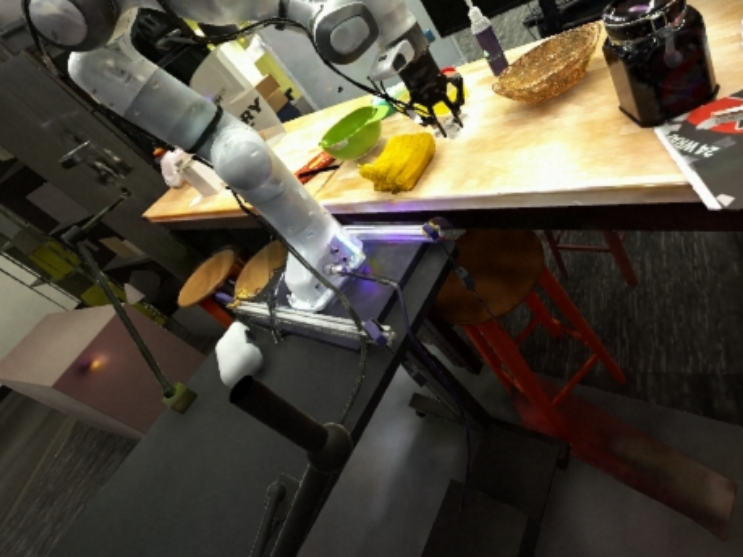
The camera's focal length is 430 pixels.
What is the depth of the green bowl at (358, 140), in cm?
119.0
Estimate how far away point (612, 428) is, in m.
1.316
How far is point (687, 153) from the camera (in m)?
0.603
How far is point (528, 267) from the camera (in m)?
1.058
